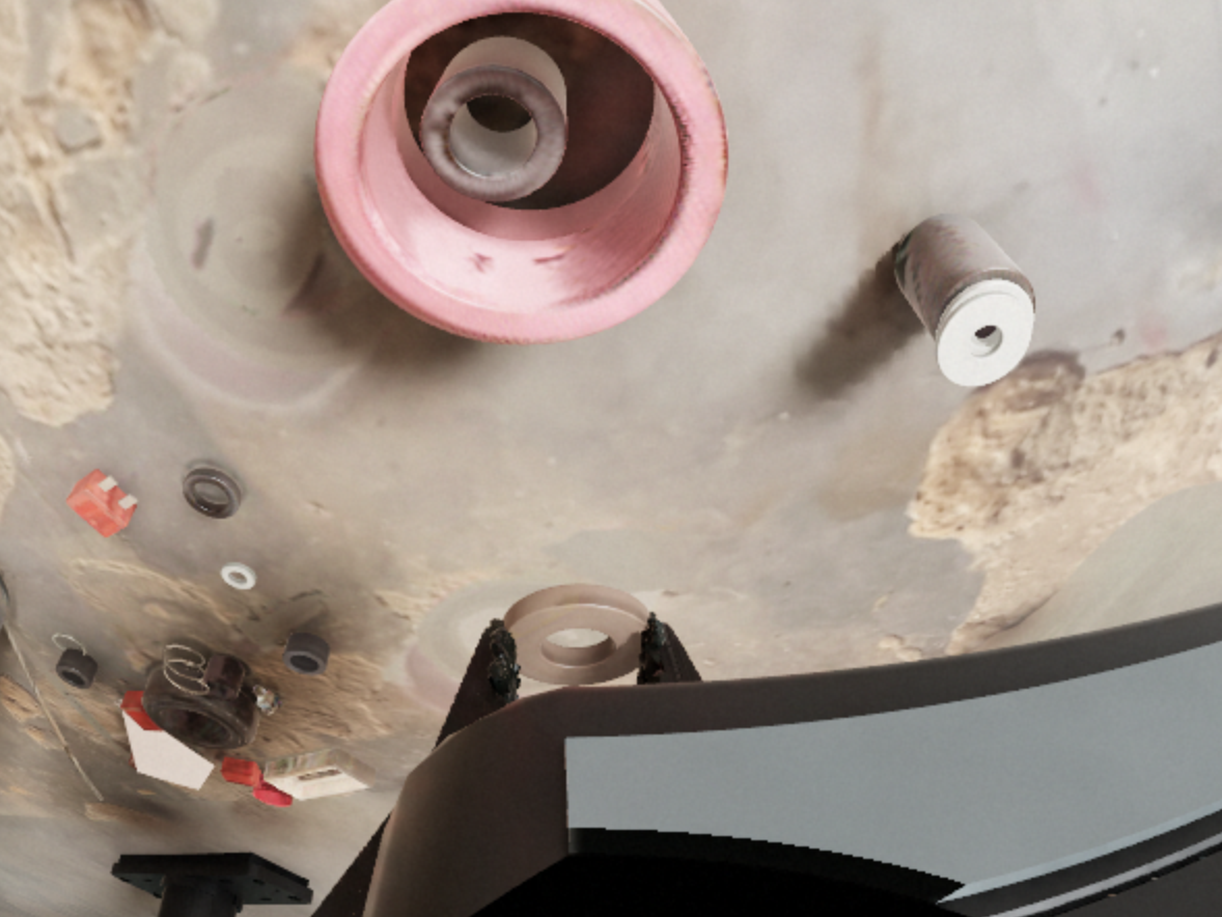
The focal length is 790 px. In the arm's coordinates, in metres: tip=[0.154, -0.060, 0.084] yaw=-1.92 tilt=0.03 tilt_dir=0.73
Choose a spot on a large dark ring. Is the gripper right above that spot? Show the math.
Large dark ring: at (200, 727)
Where the gripper would land: (572, 320)
Offset right in the image ~ -0.175 m
Offset up in the image ~ -0.228 m
Image right, in the arm's axes = (cos(yaw), sin(yaw)) = (cos(-1.92), sin(-1.92)) = (-0.342, -0.940)
Image up, in the arm's axes = (-sin(yaw), cos(yaw)) = (0.940, -0.342)
Move = offset right * image right + offset up * image up = -0.175 * (-0.342, -0.940) + (-0.228) * (0.940, -0.342) = (-0.154, 0.242) m
Target = tip + move = (0.154, -0.060) + (-0.154, 0.242) = (0.000, 0.182) m
Length of the move = sqrt((-0.154)**2 + 0.242**2) = 0.287 m
Lined up (within 0.02 m)? 0.287 >= 0.02, so no
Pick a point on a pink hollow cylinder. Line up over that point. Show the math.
Pink hollow cylinder: at (378, 193)
Where the gripper would land: (572, 320)
Offset right in the image ~ -0.037 m
Offset up in the image ~ 0.054 m
Image right, in the arm's axes = (cos(yaw), sin(yaw)) = (cos(-1.92), sin(-1.92)) = (-0.342, -0.940)
Image up, in the arm's axes = (-sin(yaw), cos(yaw)) = (0.940, -0.342)
Move = offset right * image right + offset up * image up = -0.037 * (-0.342, -0.940) + 0.054 * (0.940, -0.342) = (0.063, 0.016) m
Target = tip + move = (0.154, -0.060) + (0.063, 0.016) = (0.217, -0.044) m
Length of the move = sqrt(0.063**2 + 0.016**2) = 0.065 m
Lined up to begin with (within 0.02 m)? 0.065 >= 0.02, so no
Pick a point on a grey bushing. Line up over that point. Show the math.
Grey bushing: at (459, 164)
Where the gripper would land: (572, 320)
Offset right in the image ~ -0.023 m
Offset up in the image ~ 0.053 m
Image right, in the arm's axes = (cos(yaw), sin(yaw)) = (cos(-1.92), sin(-1.92)) = (-0.342, -0.940)
Image up, in the arm's axes = (-sin(yaw), cos(yaw)) = (0.940, -0.342)
Move = offset right * image right + offset up * image up = -0.023 * (-0.342, -0.940) + 0.053 * (0.940, -0.342) = (0.058, 0.003) m
Target = tip + move = (0.154, -0.060) + (0.058, 0.003) = (0.212, -0.057) m
Length of the move = sqrt(0.058**2 + 0.003**2) = 0.058 m
Lined up to begin with (within 0.02 m)? 0.058 >= 0.02, so no
